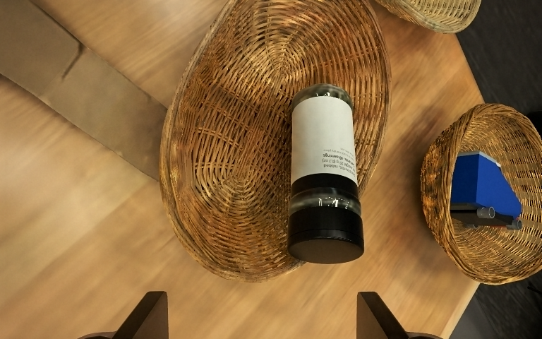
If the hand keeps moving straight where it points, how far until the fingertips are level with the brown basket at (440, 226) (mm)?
around 199 mm
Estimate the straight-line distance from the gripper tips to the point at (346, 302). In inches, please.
around 9.3 in
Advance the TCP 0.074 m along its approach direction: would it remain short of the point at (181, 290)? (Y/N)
Y
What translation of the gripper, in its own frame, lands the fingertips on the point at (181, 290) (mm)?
left: 61 mm / down: 43 mm / forward: 125 mm
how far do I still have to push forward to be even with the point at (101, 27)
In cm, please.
around 11.2 cm
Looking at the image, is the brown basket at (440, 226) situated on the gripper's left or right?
right
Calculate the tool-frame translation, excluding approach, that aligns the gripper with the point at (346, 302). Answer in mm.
right: 73 mm / down: 87 mm
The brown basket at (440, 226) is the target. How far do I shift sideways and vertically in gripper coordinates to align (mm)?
right: 154 mm / down: 14 mm
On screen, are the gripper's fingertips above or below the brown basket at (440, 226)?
below
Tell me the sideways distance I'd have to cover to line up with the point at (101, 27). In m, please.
left: 0.105 m
